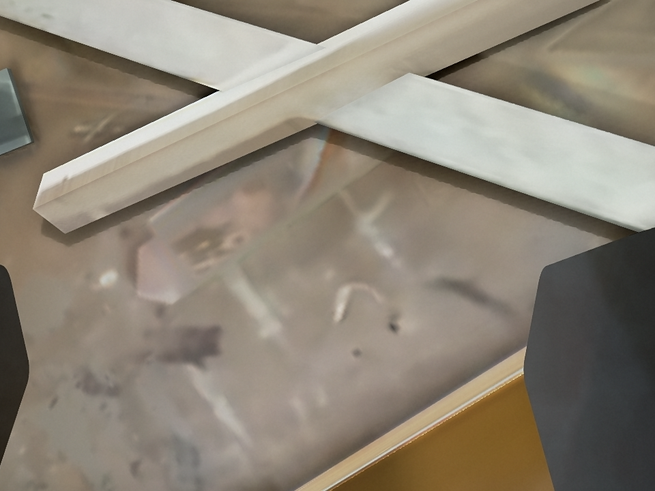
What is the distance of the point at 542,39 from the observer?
10.14 inches

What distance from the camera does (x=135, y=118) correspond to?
306 millimetres

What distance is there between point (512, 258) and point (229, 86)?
0.317 feet

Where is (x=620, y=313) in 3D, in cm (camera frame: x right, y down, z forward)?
(1.8, 0.4, 5.8)

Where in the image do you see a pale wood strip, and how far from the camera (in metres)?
(463, 26), 0.253 metres

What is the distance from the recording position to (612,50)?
0.251m

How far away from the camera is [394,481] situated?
0.520ft

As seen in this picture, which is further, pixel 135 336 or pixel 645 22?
pixel 135 336

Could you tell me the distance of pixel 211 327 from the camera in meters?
0.304

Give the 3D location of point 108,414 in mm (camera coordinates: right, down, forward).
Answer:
(-74, 57, 322)

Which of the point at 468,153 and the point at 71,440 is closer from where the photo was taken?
the point at 468,153

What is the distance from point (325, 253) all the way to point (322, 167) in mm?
26

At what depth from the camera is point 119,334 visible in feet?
1.040

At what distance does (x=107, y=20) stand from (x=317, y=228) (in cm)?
9.3

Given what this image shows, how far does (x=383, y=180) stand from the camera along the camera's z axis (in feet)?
0.912

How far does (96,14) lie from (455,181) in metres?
0.124

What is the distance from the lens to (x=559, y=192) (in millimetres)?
252

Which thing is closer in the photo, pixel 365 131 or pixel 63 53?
pixel 365 131
